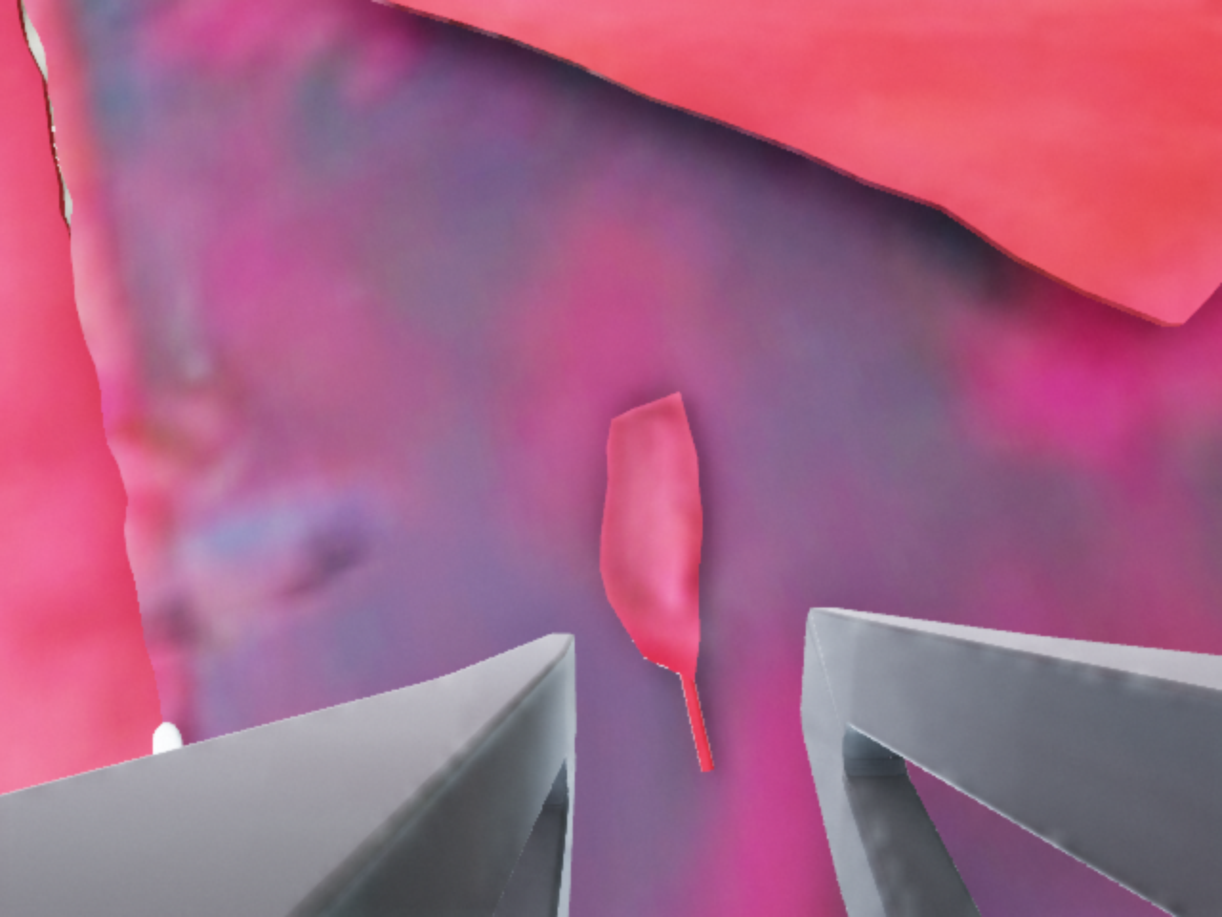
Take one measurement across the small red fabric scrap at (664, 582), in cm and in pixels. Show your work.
Actual size ≈ 1.5 cm
Edge pixels: (605, 585), (698, 581)
Apparent size = √((698 − 605)² + (585 − 581)²) = 93 px
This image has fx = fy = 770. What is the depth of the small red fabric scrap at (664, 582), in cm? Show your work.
Depth = focal length × actual size ÷ apparent size = 770 × 1.5 ÷ 93 = 12.4 cm
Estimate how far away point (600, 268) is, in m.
0.142
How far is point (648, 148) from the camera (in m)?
0.148
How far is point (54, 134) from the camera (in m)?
0.167
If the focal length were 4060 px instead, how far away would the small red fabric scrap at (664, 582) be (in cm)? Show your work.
Depth = focal length × actual size ÷ apparent size = 4060 × 1.5 ÷ 93 = 65.5 cm
